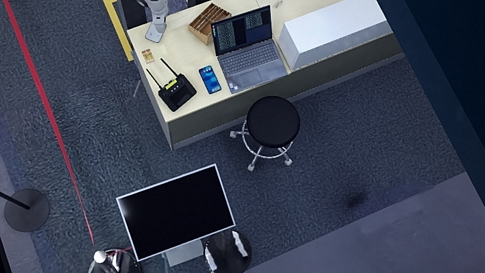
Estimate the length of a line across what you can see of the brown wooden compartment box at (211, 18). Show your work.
Physical size ≈ 21.9 cm
Edge pixels: (196, 36), (220, 8)
Size in the image = √((220 - 196)² + (36 - 8)²) = 37 px
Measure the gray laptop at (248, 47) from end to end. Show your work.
Physical size ≈ 41.9 cm
Edge pixels: (238, 14), (260, 84)
Size in the image = √((260 - 238)² + (84 - 14)²) = 73 px
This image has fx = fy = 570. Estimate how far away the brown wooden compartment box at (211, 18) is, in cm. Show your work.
Distance = focal length × physical size / size in the image = 570 × 21.9 / 37 = 337.4 cm
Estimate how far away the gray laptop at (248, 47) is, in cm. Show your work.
Distance = focal length × physical size / size in the image = 570 × 41.9 / 73 = 327.2 cm
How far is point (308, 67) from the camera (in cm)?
344.3
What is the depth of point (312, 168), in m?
3.96
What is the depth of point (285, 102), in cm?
356.6
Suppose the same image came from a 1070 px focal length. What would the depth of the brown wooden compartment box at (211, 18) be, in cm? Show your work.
Distance = focal length × physical size / size in the image = 1070 × 21.9 / 37 = 633.3 cm
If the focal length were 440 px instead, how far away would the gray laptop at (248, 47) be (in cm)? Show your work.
Distance = focal length × physical size / size in the image = 440 × 41.9 / 73 = 252.5 cm
